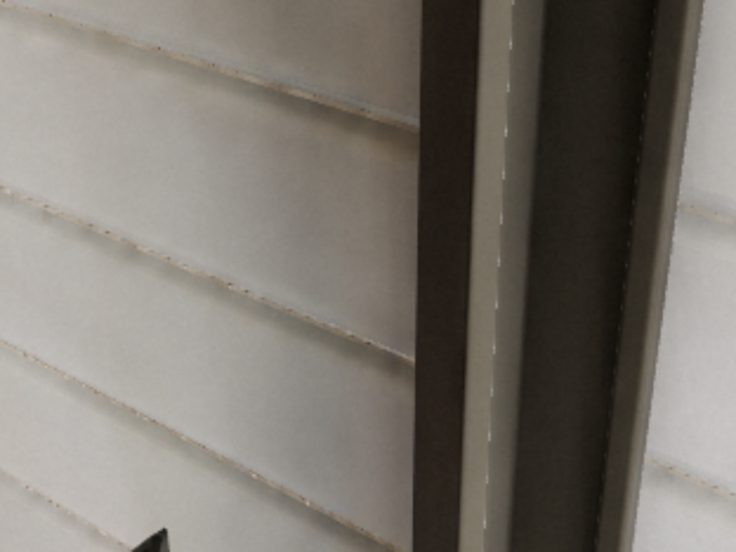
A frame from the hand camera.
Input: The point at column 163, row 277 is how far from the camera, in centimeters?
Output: 16.6 centimeters
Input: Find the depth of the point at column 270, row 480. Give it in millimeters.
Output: 169 millimeters
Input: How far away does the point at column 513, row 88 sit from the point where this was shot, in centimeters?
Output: 11.3 centimeters
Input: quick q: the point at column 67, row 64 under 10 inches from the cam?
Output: Yes
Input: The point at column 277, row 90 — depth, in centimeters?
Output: 14.1 centimeters
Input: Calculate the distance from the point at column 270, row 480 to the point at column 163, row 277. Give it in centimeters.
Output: 3.0 centimeters
